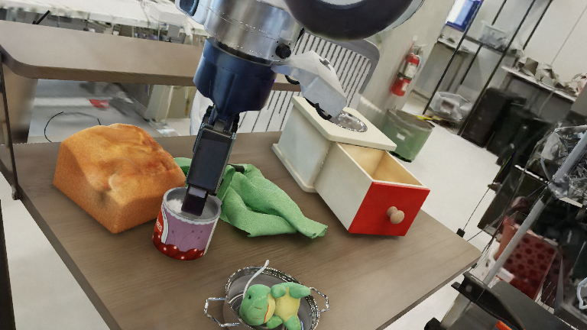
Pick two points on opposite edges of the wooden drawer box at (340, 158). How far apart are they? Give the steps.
Real size ≈ 28.5 cm
Edge pixels: (290, 113), (411, 223)
Apparent size = sqrt((411 - 290)^2 + (223 - 113)^2) = 164 px
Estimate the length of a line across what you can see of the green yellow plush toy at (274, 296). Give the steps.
Real size ≈ 5.8 cm
Edge pixels: (244, 288), (299, 303)
Apparent size = sqrt((299 - 244)^2 + (303 - 288)^2) = 57 px
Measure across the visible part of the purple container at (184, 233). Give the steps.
Real size ≈ 6.3 cm
Edge pixels: (155, 225), (210, 241)
Apparent size = sqrt((210 - 155)^2 + (241 - 225)^2) = 57 px
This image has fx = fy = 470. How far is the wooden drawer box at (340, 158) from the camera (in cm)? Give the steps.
Depth = focal length * real size / apparent size = 470 * 28.5 / 164 = 81.7 cm
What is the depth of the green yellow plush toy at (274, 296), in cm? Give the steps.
Depth = focal length * real size / apparent size = 470 * 5.8 / 57 = 47.8 cm
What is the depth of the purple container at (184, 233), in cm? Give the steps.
Depth = focal length * real size / apparent size = 470 * 6.3 / 57 = 51.9 cm
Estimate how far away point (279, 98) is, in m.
1.328
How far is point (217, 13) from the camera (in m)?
0.412
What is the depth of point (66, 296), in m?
1.305
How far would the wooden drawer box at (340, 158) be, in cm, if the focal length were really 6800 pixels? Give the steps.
Depth = focal length * real size / apparent size = 6800 * 28.5 / 164 = 1181.7 cm
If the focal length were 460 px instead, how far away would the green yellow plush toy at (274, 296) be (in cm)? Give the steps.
Depth = focal length * real size / apparent size = 460 * 5.8 / 57 = 46.8 cm
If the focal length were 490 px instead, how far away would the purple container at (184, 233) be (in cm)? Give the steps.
Depth = focal length * real size / apparent size = 490 * 6.3 / 57 = 54.2 cm
